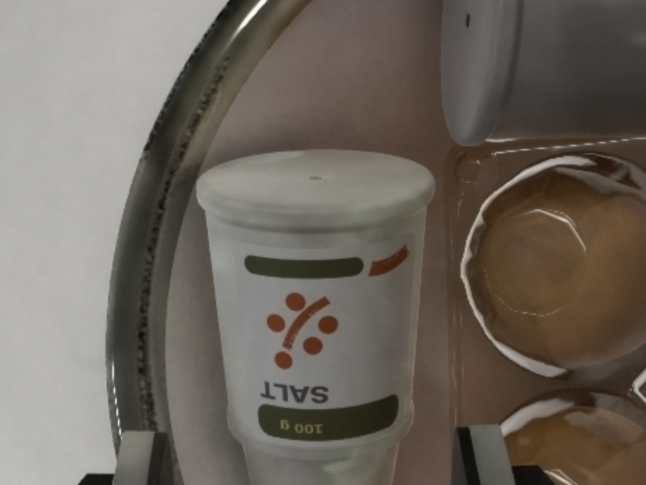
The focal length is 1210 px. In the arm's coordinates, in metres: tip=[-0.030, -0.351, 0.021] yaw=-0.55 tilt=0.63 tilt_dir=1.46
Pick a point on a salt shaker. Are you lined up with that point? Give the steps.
Salt shaker: pixel (343, 291)
Where the gripper would land if lowered straight down: (455, 435)
Gap right in the picture ≈ -0.004 m
Gap up in the picture ≈ 0.028 m
Picture right, in the arm's axes = (cos(yaw), sin(yaw)) = (cos(-0.55), sin(-0.55)) = (0.853, -0.523)
Picture up, in the arm's axes = (-sin(yaw), cos(yaw)) = (0.523, 0.853)
Move = gap right · picture right + gap up · picture up = -0.004 · (0.853, -0.523) + 0.028 · (0.523, 0.853) = (0.011, 0.026) m
Goal = tip + move = (-0.030, -0.351) + (0.011, 0.026) = (-0.019, -0.325) m
Distance to move = √(0.011² + 0.026²) = 0.028 m
Lined up (within 0.02 m)? 0.028 ≥ 0.02, so no
